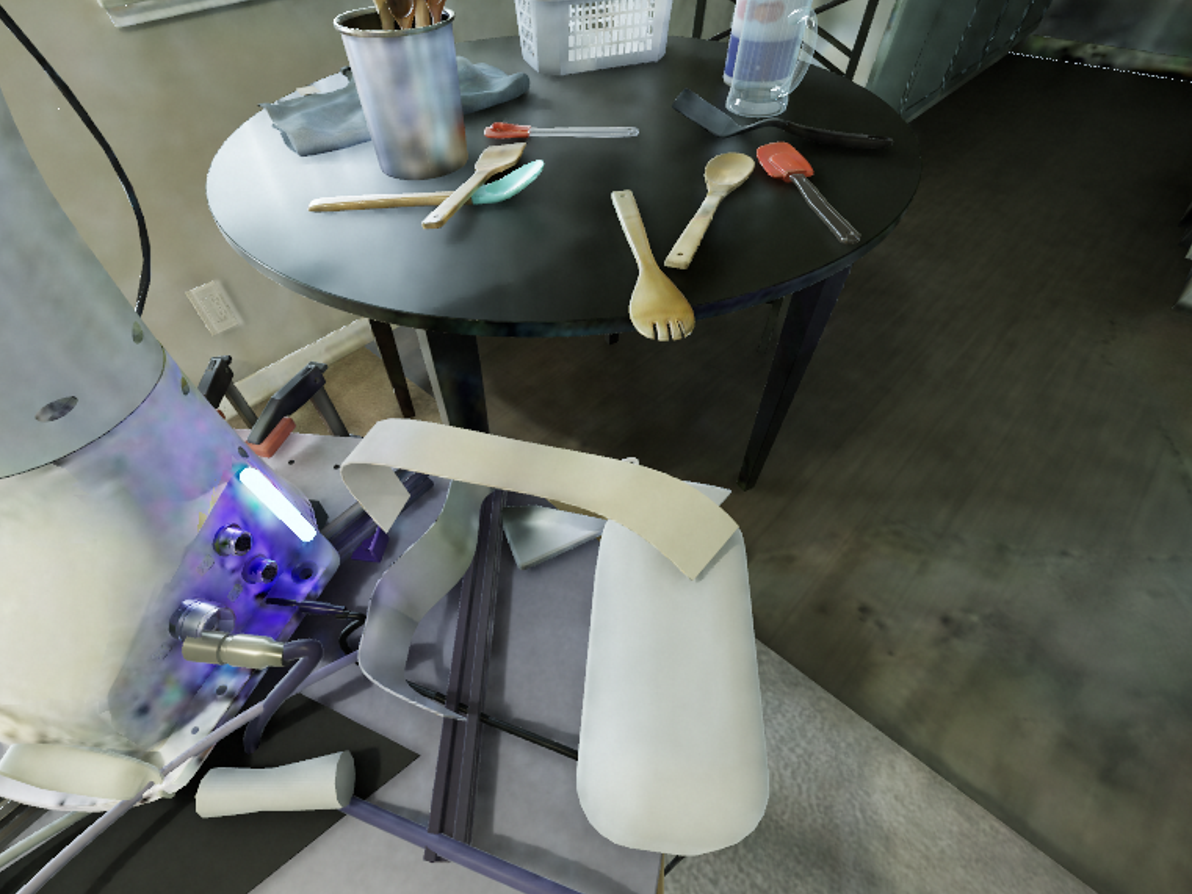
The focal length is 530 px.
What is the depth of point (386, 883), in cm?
26.7
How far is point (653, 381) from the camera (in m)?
1.598
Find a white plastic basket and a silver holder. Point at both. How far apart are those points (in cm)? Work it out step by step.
White plastic basket: pixel (536, 32), depth ≈ 93.9 cm
Silver holder: pixel (409, 71), depth ≈ 63.4 cm
Difference across the image ≈ 34.7 cm
Depth difference = 93.9 - 63.4 = 30.5 cm
Distance = √(difference across the image² + depth difference²) = √(34.7² + 30.5²) = 46.2 cm
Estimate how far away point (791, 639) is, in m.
1.104
